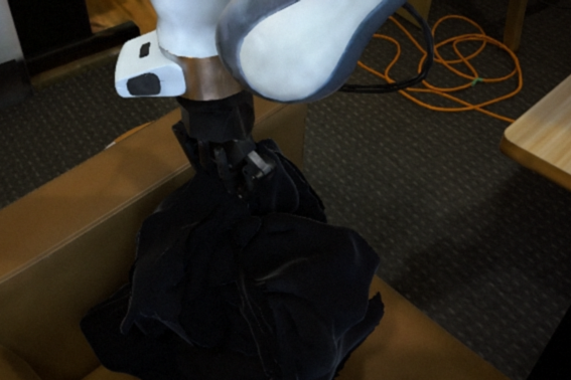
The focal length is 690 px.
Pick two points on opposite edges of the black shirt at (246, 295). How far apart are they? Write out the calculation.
Real span ≈ 27.6 cm
Opposite edges: (143, 220), (344, 366)
Apparent span = √((344 − 143)² + (366 − 220)²) = 248 px
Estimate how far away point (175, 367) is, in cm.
86.9
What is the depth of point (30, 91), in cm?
209.9
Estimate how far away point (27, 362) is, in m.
0.884
